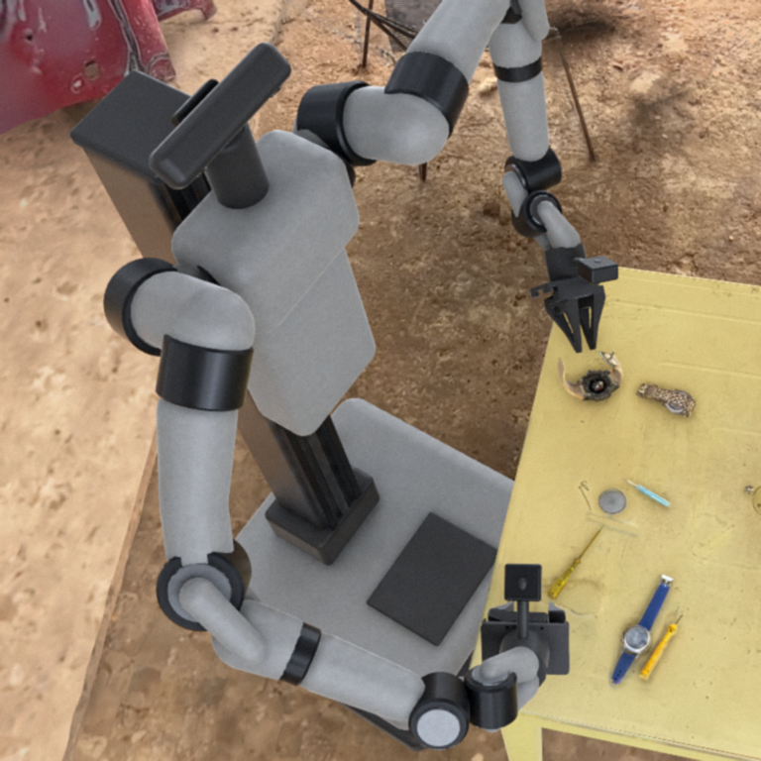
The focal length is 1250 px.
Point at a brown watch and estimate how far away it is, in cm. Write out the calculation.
Location: (683, 402)
Edges: (641, 384), (693, 409)
Apparent size = sqrt((693 - 641)^2 + (409 - 384)^2) = 58 px
True size: about 8.1 cm
Depth = focal length * true size / apparent size = 1250 * 8.1 / 58 = 174.6 cm
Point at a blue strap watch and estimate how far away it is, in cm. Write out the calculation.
Location: (641, 637)
Edges: (614, 683), (668, 575)
Apparent size = sqrt((668 - 614)^2 + (683 - 575)^2) = 121 px
True size: about 15.4 cm
Depth = focal length * true size / apparent size = 1250 * 15.4 / 121 = 159.1 cm
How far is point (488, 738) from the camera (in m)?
2.197
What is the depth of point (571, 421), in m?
1.723
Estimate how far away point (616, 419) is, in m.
1.719
